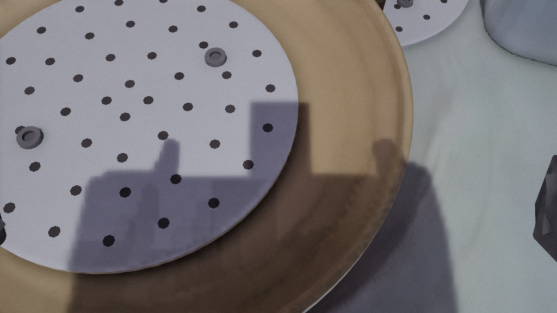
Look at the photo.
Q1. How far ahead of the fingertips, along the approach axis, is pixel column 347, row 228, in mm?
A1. 99 millimeters.

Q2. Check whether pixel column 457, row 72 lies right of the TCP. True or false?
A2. True.

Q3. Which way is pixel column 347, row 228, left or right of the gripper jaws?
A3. Right.

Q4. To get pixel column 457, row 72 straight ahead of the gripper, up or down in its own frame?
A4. Down.

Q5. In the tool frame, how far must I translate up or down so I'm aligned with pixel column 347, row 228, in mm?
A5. Down: 69 millimeters.

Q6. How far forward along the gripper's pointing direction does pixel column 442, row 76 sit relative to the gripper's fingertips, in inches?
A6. 9.0 inches.

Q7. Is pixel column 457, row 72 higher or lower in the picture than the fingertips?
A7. Higher.

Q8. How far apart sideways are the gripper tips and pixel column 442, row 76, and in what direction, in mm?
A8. Right: 113 millimeters.

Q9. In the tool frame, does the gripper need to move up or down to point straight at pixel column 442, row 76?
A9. Down.

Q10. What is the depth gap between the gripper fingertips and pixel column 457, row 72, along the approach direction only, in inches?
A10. 9.2 inches.

